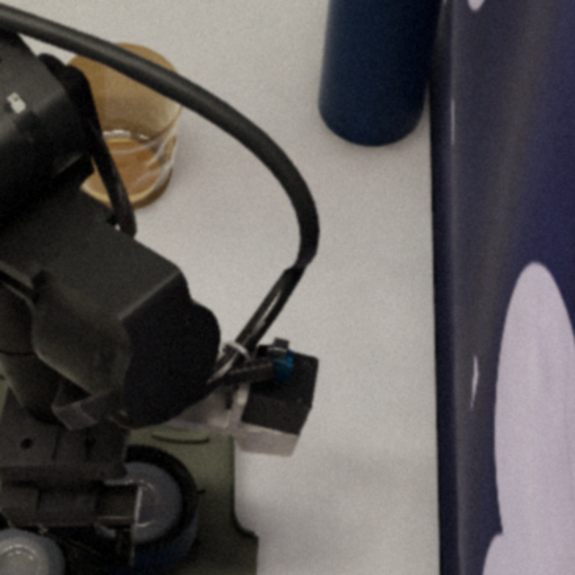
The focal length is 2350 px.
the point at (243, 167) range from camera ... 5 ft
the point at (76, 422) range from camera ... 3 ft
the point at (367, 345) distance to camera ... 4 ft
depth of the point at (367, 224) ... 5 ft
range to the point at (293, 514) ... 4 ft
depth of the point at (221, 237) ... 5 ft
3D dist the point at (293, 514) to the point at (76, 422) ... 1 ft
